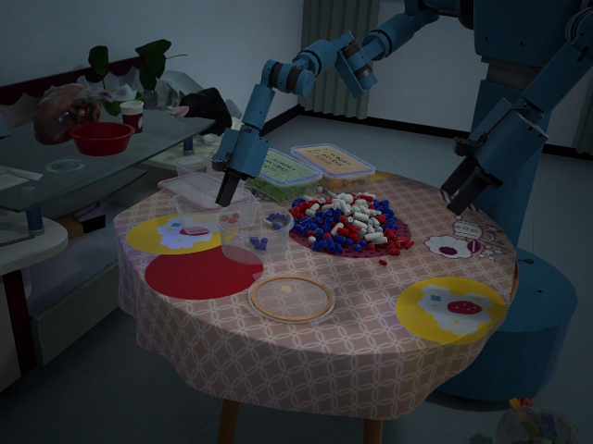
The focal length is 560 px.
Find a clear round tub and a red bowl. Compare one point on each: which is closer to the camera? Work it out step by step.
Clear round tub: at (253, 243), depth ≈ 105.5 cm
Red bowl: at (119, 138), depth ≈ 152.8 cm
Comparison: 105.5 < 152.8
Answer: clear round tub
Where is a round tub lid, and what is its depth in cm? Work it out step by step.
Location: (277, 294)
Opposite edges: (248, 291), (334, 302)
Apparent size = √((334 - 248)² + (302 - 291)²) = 87 px
Actual size ≈ 15.3 cm
Depth = focal length · actual size / apparent size = 560 · 15.3 / 87 = 98.5 cm
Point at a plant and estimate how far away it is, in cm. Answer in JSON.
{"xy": [155, 56], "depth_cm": 212.9}
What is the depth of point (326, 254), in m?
1.141
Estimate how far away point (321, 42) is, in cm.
131.5
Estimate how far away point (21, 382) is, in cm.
150.9
